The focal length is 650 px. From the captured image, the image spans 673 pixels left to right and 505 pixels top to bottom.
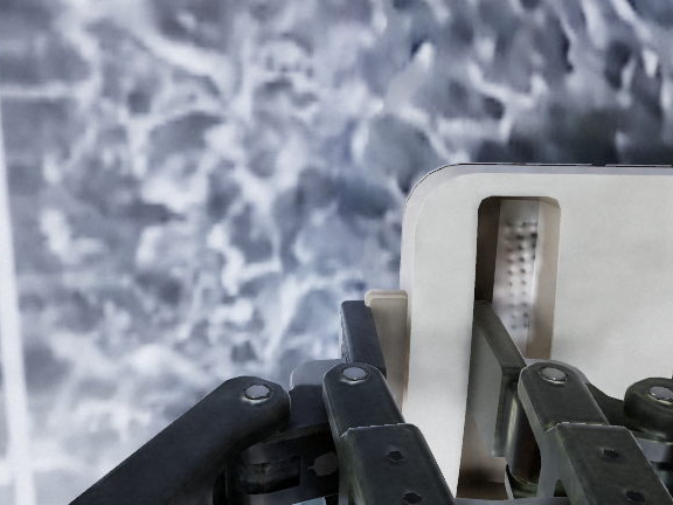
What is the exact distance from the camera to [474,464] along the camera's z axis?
0.182 meters

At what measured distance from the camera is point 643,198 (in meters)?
0.150

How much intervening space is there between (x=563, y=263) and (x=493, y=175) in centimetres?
2.6

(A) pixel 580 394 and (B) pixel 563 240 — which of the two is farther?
(B) pixel 563 240

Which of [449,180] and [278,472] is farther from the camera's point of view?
[449,180]

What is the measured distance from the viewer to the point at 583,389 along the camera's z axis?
11.8 centimetres

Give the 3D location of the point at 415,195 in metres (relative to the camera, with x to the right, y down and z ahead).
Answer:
(0.020, -0.014, 0.161)

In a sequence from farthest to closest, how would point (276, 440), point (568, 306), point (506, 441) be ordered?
point (568, 306) → point (506, 441) → point (276, 440)

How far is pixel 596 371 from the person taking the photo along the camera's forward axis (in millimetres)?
156

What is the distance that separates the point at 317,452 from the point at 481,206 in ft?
0.252

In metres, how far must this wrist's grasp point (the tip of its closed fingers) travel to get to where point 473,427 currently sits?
0.034

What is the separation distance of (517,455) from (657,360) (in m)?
0.053

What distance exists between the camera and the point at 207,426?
105 millimetres

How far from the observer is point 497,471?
182 mm

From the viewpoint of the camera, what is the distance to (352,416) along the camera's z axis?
10.8 centimetres

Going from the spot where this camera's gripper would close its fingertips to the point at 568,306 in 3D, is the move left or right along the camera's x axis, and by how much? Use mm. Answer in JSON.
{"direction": "right", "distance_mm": 35}

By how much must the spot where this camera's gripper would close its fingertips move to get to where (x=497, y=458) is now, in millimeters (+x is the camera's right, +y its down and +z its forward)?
(25, 36, 12)

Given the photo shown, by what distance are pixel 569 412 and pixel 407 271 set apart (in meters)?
0.058

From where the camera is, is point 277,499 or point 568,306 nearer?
point 277,499

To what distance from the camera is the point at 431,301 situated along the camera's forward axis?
15.1 cm

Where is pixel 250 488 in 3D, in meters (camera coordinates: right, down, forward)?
(-0.015, 0.041, 0.114)

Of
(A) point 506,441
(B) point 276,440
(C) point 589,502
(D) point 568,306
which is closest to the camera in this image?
(C) point 589,502

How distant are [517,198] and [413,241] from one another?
0.031 meters

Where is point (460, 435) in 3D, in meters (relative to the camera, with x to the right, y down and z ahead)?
(0.031, 0.045, 0.161)

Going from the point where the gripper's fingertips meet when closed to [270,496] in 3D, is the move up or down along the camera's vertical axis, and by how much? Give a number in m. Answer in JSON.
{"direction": "down", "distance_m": 0.022}

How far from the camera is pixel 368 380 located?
11.9 cm
